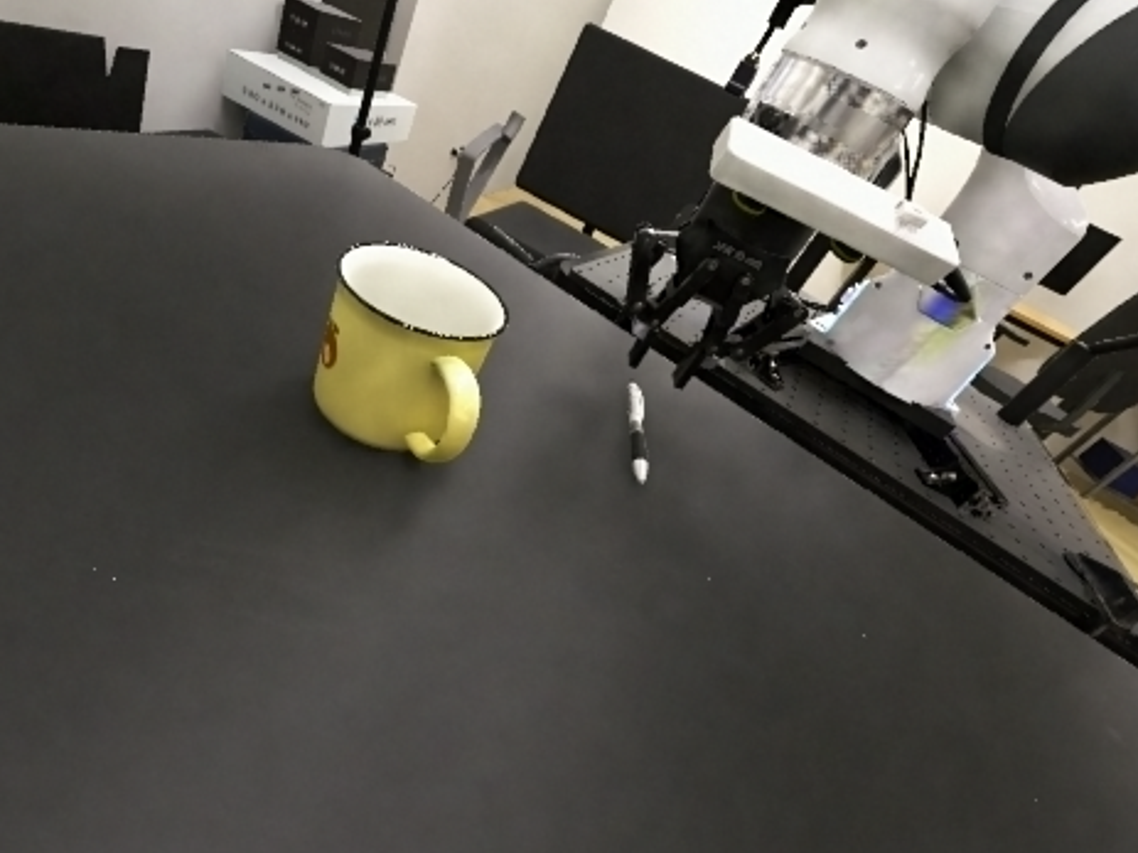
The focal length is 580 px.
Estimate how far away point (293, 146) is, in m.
0.67
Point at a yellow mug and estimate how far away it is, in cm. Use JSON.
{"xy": [384, 323], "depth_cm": 27.6}
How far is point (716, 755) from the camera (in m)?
0.26
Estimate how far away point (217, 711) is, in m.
0.20
